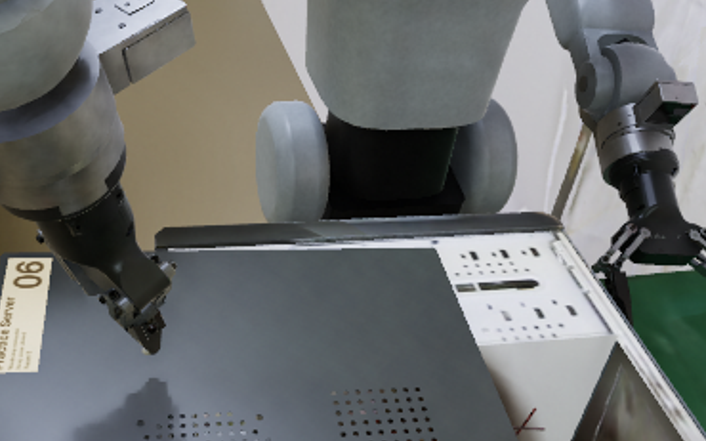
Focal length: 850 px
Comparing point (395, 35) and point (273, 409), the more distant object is point (395, 35).
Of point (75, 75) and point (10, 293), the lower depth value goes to point (75, 75).
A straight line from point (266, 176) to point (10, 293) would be 35 cm long.
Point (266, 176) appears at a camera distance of 91 cm.
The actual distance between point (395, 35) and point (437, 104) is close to 9 cm.
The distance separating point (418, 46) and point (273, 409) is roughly 37 cm.
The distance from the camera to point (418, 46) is 78 cm.
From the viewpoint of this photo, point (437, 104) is 83 cm away.
